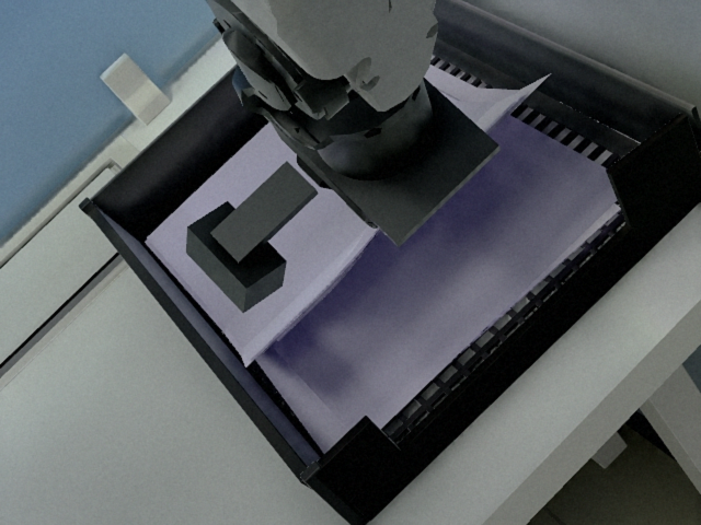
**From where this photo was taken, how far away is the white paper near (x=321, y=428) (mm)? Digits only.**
741

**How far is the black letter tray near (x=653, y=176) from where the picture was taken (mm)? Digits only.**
675

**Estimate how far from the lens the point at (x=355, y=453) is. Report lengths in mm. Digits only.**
657

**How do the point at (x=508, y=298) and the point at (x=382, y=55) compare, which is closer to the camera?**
point at (x=382, y=55)

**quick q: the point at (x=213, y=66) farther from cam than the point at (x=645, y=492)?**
no

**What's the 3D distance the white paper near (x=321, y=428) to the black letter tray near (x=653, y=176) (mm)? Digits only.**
232

